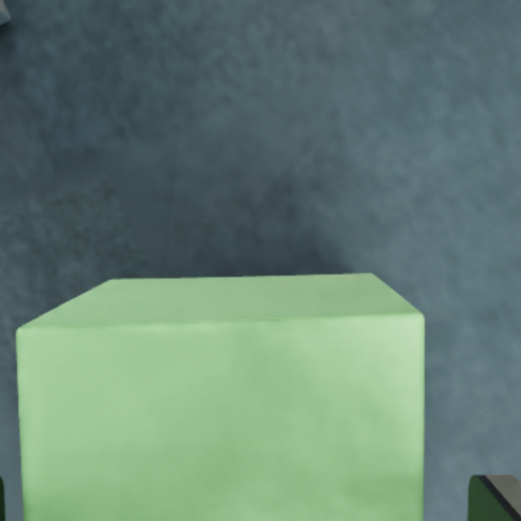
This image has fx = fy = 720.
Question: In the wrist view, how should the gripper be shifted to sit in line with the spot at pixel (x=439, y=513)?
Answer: Right by 0.071 meters, then down by 0.054 meters

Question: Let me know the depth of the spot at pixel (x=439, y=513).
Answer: 0.264 meters

